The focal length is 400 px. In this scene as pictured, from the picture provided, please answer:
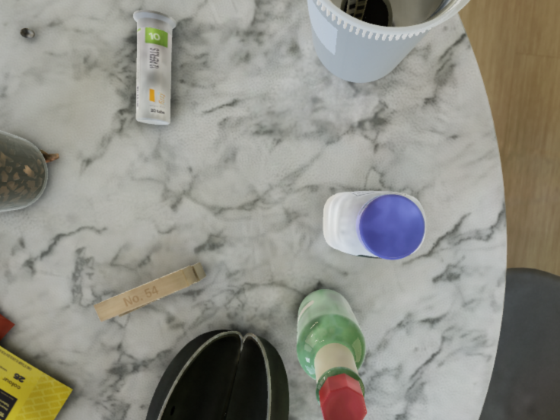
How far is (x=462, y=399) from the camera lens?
1.162 feet

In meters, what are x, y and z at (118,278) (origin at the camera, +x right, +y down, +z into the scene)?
(-0.146, 0.063, 0.374)

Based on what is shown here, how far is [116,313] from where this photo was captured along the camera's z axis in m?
0.32

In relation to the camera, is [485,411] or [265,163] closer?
[265,163]

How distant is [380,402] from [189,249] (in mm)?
229

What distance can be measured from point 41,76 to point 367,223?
0.33 metres

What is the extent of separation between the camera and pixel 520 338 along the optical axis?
0.64 m

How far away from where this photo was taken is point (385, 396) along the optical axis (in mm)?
359

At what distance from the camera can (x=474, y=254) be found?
35.4 cm

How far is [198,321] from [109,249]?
104 millimetres

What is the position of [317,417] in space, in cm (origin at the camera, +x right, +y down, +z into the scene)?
(3.6, 19.6, 36.3)

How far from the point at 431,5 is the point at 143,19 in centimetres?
22.6

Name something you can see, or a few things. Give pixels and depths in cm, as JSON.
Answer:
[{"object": "green bottle", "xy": [336, 351], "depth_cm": 23.0}, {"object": "light tan block", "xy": [144, 290], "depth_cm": 32.2}, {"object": "translucent container", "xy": [373, 48], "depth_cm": 26.5}, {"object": "white tube", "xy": [147, 20], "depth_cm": 34.1}, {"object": "yellow packet", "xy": [17, 415], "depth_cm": 37.4}]

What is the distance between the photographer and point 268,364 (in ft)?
1.04

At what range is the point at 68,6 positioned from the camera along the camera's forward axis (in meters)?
0.38

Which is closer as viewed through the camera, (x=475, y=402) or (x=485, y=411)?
(x=475, y=402)

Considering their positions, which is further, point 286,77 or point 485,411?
point 485,411

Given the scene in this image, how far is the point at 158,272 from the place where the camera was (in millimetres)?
372
